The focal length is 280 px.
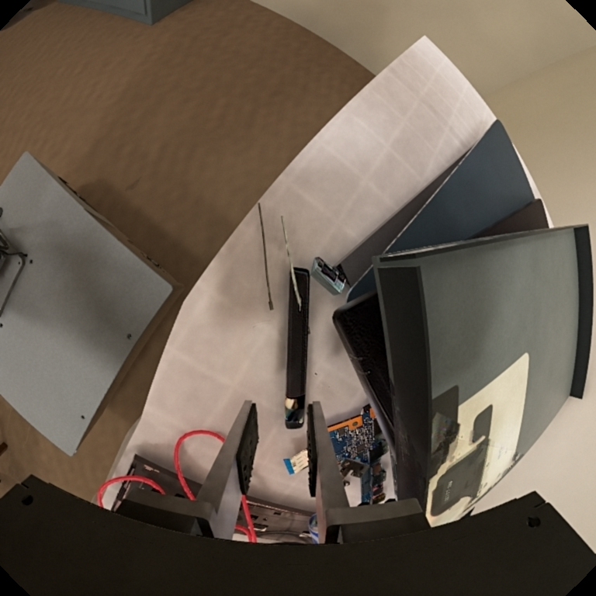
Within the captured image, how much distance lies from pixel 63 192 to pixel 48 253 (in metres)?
0.142

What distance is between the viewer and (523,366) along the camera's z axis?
0.521 ft

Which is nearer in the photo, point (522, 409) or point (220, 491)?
point (220, 491)

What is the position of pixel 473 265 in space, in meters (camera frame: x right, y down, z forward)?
(0.096, -0.018, 0.129)

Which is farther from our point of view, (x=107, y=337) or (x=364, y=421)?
(x=107, y=337)

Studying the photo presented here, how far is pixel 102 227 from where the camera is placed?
18.54 inches

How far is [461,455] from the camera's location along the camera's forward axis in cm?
14.0

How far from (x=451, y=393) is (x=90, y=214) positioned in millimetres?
668

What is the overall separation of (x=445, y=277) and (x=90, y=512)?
0.538 feet

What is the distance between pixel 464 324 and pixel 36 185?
80.5 cm

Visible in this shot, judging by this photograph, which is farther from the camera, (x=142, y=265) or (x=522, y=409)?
(x=142, y=265)

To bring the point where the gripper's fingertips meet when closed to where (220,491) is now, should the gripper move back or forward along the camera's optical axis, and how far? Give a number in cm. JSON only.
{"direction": "back", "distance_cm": 6.5}

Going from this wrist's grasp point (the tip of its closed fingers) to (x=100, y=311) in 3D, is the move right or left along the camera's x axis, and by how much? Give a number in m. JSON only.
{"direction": "left", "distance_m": 0.410}

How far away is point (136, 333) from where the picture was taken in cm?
50.9

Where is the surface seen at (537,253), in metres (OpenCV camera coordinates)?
(0.191, -0.036, 0.160)

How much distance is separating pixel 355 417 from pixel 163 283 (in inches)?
18.77

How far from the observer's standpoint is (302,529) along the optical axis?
180 mm

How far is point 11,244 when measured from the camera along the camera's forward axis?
0.385m

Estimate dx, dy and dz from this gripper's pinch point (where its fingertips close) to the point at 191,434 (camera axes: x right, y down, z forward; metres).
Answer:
(-0.063, 0.025, 0.024)

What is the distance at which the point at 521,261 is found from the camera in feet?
0.490

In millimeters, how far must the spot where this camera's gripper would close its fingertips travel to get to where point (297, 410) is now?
40

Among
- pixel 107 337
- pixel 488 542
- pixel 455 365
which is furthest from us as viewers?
pixel 107 337

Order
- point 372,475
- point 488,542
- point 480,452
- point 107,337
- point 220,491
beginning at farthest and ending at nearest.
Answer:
point 107,337 > point 372,475 > point 480,452 > point 220,491 > point 488,542

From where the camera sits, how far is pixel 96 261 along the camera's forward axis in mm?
472

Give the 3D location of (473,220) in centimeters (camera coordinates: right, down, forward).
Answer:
(14.1, -6.2, 18.4)

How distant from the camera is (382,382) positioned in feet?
0.479

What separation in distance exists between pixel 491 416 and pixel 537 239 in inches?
5.62
